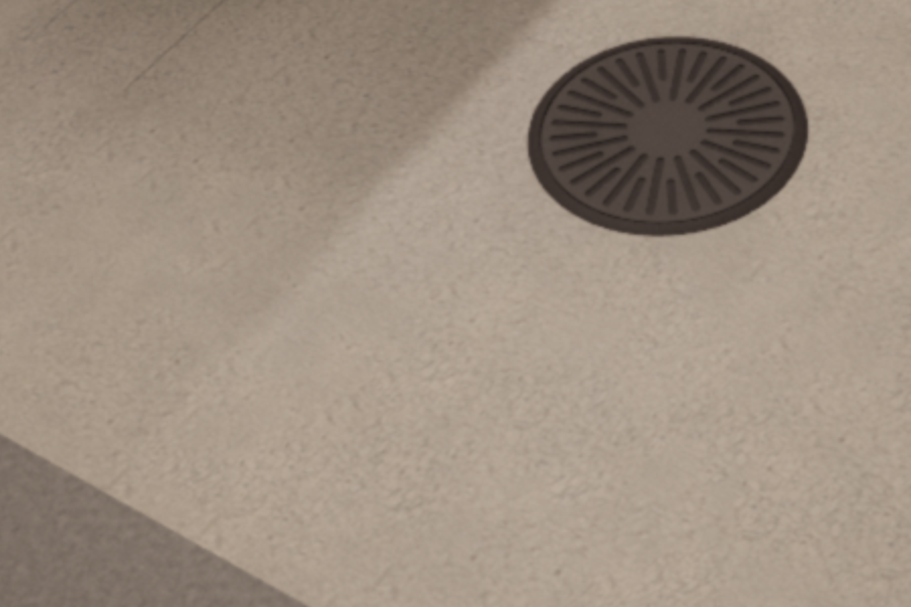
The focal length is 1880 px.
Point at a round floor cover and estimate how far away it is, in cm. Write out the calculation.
Location: (654, 146)
Endpoints: (528, 136), (807, 136)
Size in pixels = 807 - 528 = 279 px
True size ≈ 22.9 cm
Depth = focal length * true size / size in pixels = 1880 * 22.9 / 279 = 154.3 cm
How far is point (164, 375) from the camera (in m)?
1.42
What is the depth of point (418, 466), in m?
1.35
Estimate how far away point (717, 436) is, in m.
1.34
